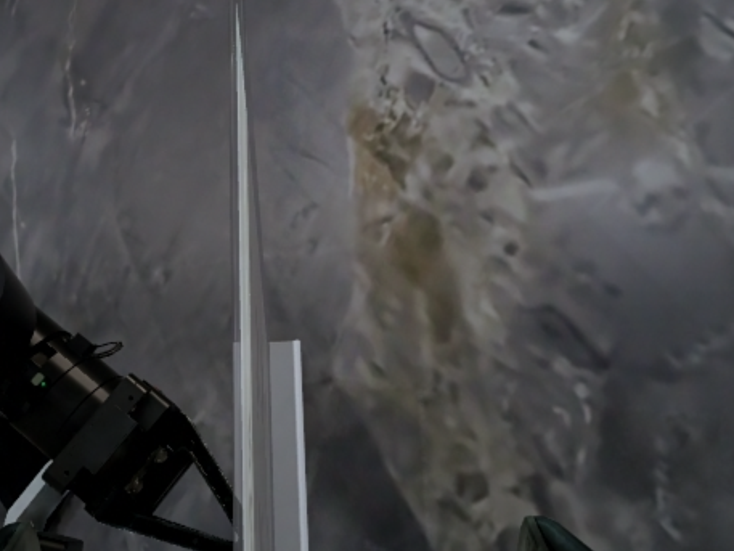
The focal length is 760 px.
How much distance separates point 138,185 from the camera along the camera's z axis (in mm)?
664

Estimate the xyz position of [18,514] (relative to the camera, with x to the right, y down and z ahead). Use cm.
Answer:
(-17.5, 12.0, 37.0)

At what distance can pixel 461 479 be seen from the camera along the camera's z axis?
445 mm

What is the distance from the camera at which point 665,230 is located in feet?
1.396

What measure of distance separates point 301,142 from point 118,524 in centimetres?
31.3

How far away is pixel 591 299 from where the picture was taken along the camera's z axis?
1.429 feet

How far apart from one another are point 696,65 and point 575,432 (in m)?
0.216

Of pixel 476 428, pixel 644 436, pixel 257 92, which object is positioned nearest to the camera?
pixel 644 436

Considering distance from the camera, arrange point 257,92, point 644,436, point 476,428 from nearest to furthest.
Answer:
point 644,436
point 476,428
point 257,92

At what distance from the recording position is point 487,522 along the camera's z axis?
43.1 centimetres

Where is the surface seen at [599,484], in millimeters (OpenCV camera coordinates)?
(119, 107, 408)

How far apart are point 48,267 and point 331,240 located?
0.322 m

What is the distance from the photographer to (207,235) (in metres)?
0.602

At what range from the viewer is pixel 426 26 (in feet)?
1.792

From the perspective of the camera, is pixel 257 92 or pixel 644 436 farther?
pixel 257 92

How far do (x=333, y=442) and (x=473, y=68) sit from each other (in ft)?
0.870

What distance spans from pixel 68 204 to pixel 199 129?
17.0 centimetres

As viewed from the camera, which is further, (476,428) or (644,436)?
(476,428)

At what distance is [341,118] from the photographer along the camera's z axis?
56.4cm

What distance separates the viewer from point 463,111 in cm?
51.1

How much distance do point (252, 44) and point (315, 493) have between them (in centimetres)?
37.3

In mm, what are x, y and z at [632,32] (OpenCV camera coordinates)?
(156, -145, 466)
